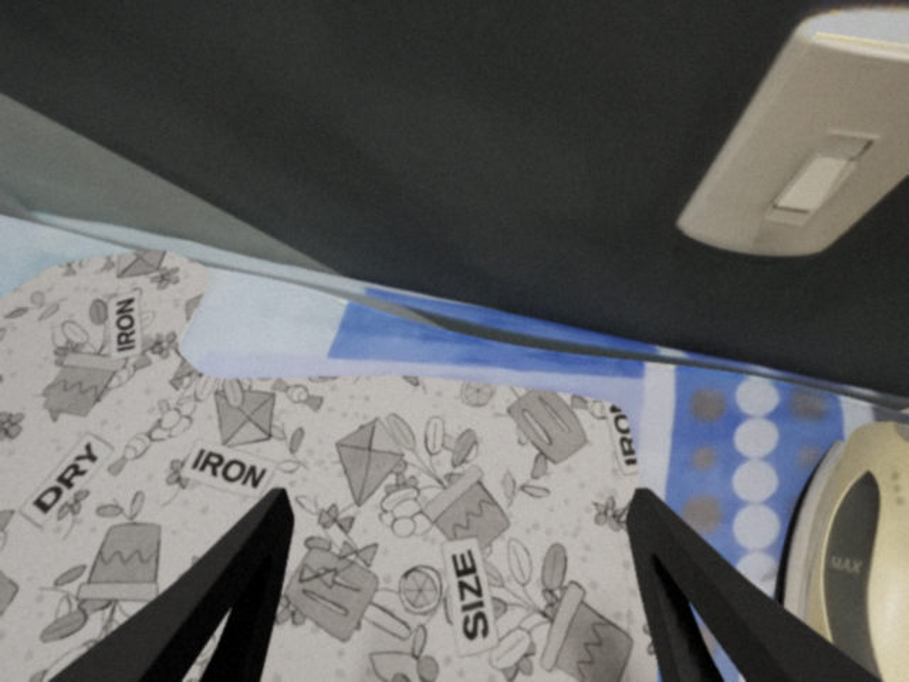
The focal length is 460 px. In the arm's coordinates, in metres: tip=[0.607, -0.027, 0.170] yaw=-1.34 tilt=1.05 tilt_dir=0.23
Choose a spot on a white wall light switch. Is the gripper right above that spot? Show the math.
White wall light switch: at (794, 124)
Spot straight below the gripper: (455, 537)
Gap right in the picture ≈ 0.140 m
Gap up in the picture ≈ 0.151 m
Picture right, in the arm's axes = (cos(yaw), sin(yaw)) = (cos(-1.34), sin(-1.34)) = (0.229, -0.973)
Picture up, in the arm's axes = (-sin(yaw), cos(yaw)) = (0.973, 0.229)
Move = gap right · picture right + gap up · picture up = 0.140 · (0.229, -0.973) + 0.151 · (0.973, 0.229) = (0.179, -0.102) m
New position = tip + move = (0.607, -0.027) + (0.179, -0.102) = (0.786, -0.129) m
Length of the move = √(0.179² + (-0.102)²) = 0.206 m
Lined up (within 0.02 m)? 0.206 ≥ 0.02, so no
